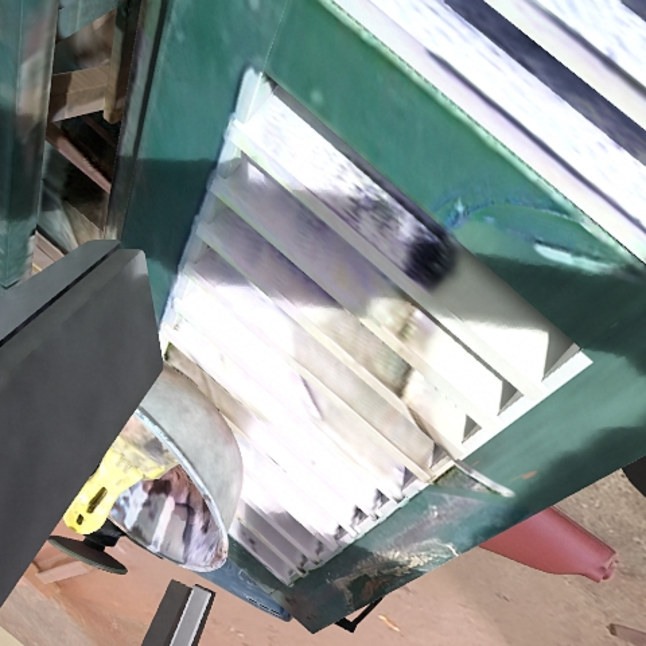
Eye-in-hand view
1. Relative to the gripper, where exactly is the spot at (x=545, y=19): left/right, above/below, ahead/behind (millimetres)? Answer in a sentence.
Go 46 millimetres to the right, 30 millimetres up and 191 millimetres forward.
2. Relative to the gripper, where exactly is the spot at (x=186, y=432): left/right, above/below, ahead/behind (millimetres)? Answer in a sentence.
Go 164 millimetres to the left, 243 millimetres down and 319 millimetres forward.
3. gripper has to go right for the spot at (x=629, y=261)?
Yep.
4. Advance the TCP 100 millimetres along its approach direction: would it remain short of the spot at (x=629, y=261)?
Yep.
